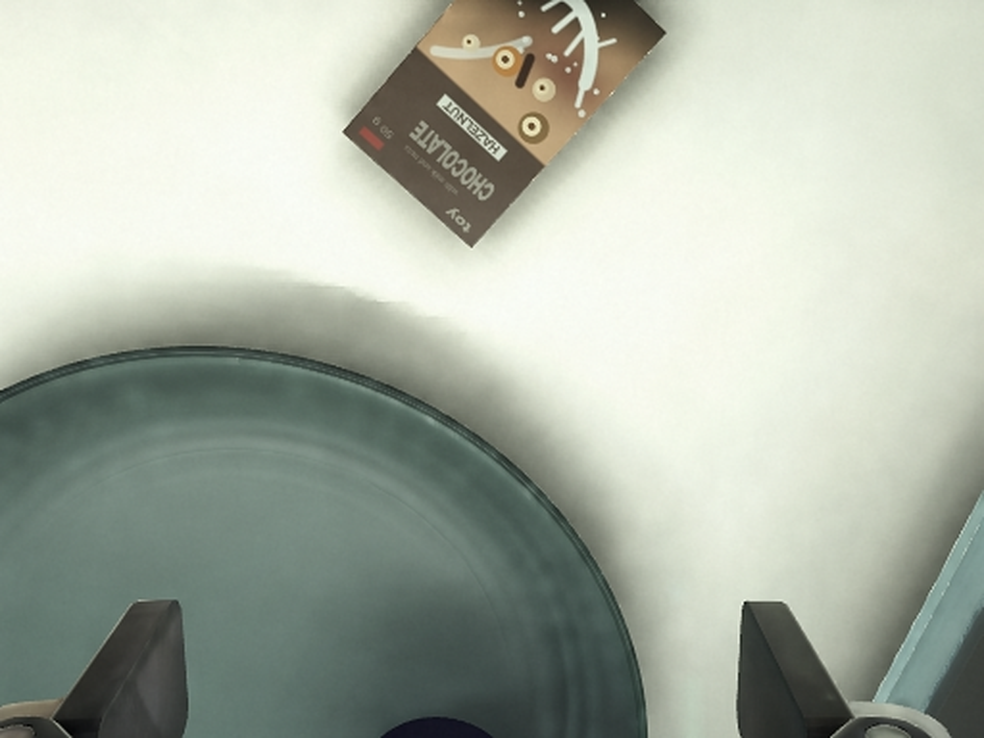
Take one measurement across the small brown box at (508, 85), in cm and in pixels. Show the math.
Physical span: about 4.8 cm
Edges: (436, 20), (568, 140)
Span in the image = sqrt((568 - 436)^2 + (140 - 20)^2) = 178 px
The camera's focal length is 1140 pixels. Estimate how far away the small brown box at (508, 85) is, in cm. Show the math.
Depth = focal length * physical span / span in the image = 1140 * 4.8 / 178 = 30.7 cm
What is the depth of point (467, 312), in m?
0.342
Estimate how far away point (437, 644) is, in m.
0.364
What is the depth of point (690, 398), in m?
0.349
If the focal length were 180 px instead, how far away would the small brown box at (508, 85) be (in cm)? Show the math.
Depth = focal length * physical span / span in the image = 180 * 4.8 / 178 = 4.9 cm
